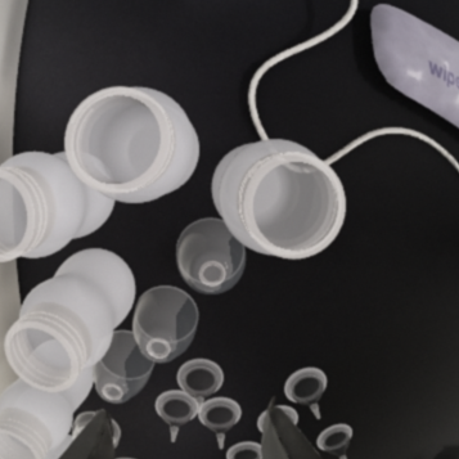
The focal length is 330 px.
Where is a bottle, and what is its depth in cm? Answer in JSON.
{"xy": [58, 318], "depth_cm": 13.4}
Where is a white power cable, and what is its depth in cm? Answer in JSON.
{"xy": [293, 49], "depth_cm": 15.4}
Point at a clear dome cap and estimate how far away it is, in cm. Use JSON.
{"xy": [216, 271], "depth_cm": 17.3}
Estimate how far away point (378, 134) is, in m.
0.180
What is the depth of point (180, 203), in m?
0.207
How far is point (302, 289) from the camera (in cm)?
22.1
